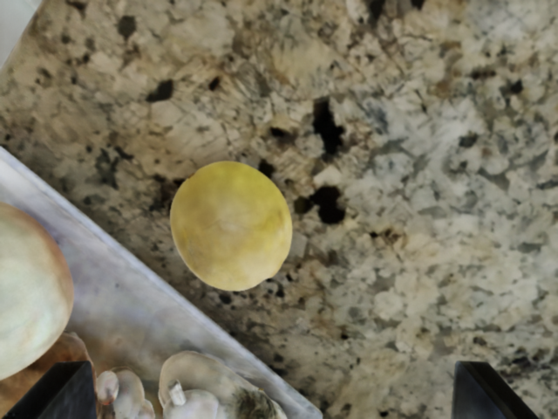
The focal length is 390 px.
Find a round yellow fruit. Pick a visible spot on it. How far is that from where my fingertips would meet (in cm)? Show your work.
Where the fingertips would meet: at (274, 367), depth ≈ 10.6 cm
Round yellow fruit: at (211, 213), depth ≈ 16.6 cm
Ahead = object depth - fingertip depth = 16.6 - 10.6 = 6.0 cm
Right of the fingertips ≈ -2.7 cm
Down from the fingertips ≈ -4.1 cm
Distance = √(ahead² + right² + down²) = √(6.0² + (-2.7)² + (-4.1)²) = 7.8 cm
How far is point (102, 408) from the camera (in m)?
0.231
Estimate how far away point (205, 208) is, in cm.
16.7
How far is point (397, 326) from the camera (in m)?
0.227
